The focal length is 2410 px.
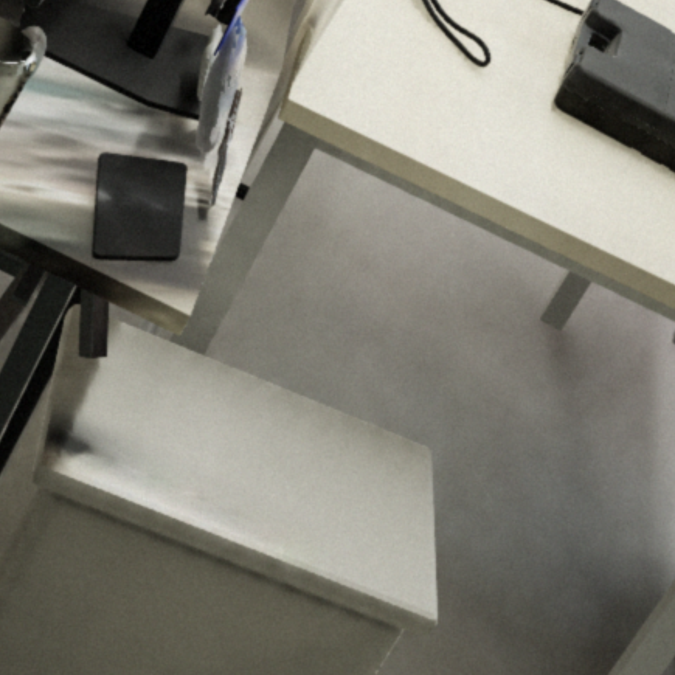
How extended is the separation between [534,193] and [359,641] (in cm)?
49.3

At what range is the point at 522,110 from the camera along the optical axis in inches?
103.44

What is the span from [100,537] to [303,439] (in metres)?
0.275

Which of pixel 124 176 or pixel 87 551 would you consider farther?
pixel 87 551

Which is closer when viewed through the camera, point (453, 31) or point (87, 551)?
point (87, 551)

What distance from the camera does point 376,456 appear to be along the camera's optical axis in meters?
2.516

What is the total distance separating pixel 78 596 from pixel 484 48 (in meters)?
0.772

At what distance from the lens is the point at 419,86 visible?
8.385 feet

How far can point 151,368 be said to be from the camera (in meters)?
2.455

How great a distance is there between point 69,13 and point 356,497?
0.565 m

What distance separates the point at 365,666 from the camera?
2.380m

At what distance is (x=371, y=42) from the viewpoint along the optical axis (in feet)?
8.498

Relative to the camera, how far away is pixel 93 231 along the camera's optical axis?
199.4 centimetres

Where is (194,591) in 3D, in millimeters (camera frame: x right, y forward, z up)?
(-138, 2333, -246)

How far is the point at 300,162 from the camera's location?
2475 mm

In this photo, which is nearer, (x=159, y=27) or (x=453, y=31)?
(x=159, y=27)

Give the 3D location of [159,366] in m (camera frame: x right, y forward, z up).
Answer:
(-0.183, 2.464, -0.030)
